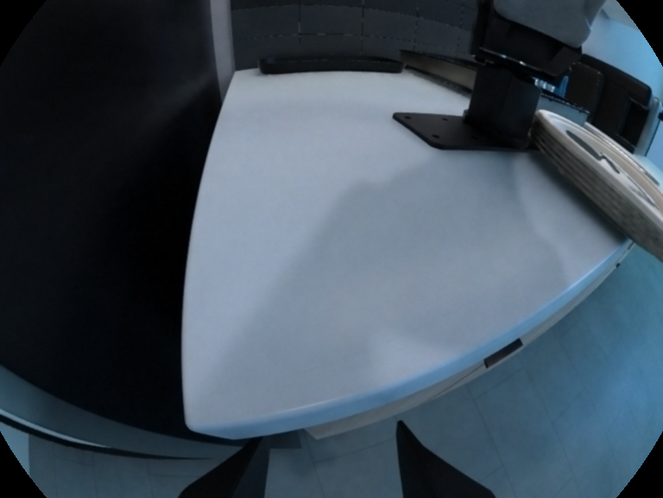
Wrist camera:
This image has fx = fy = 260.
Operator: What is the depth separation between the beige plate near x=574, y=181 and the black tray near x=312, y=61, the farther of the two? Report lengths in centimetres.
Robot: 24.5
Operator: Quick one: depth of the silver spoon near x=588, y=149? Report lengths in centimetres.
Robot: 13.3
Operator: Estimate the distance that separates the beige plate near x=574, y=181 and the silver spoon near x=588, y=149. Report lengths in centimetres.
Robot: 6.4
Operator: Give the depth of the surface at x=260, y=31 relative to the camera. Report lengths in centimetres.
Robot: 41.5
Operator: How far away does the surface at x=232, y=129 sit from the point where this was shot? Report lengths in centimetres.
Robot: 17.7
